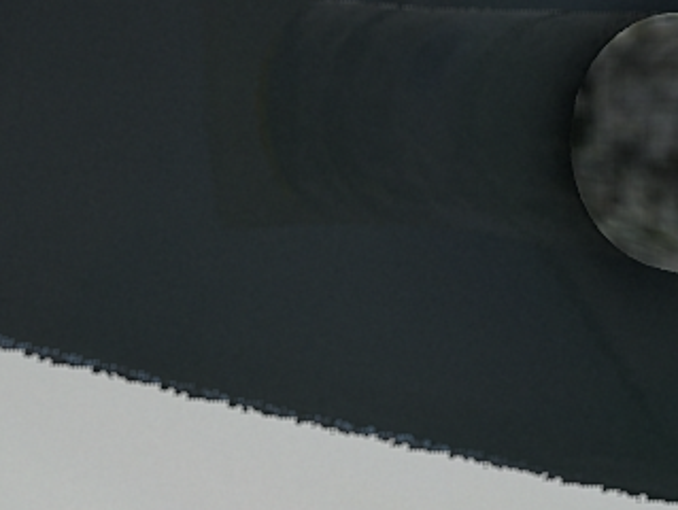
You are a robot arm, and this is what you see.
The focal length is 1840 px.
The extra depth of the spot at pixel x=560, y=498 over the spot at pixel x=103, y=338 is 0.034m.
The depth at the spot at pixel x=232, y=347 is 0.221m.
The distance from the camera to the spot at pixel x=247, y=304 is 0.221m.
The spot at pixel x=632, y=13 sits 0.242m from the camera.
The spot at pixel x=415, y=162 has a depth from the camera of 0.229m.
The camera is separated from the spot at pixel x=262, y=234 by 0.221m.
Measured in 3D, the distance from the spot at pixel x=247, y=304 to the spot at pixel x=232, y=347 is 0.005m.
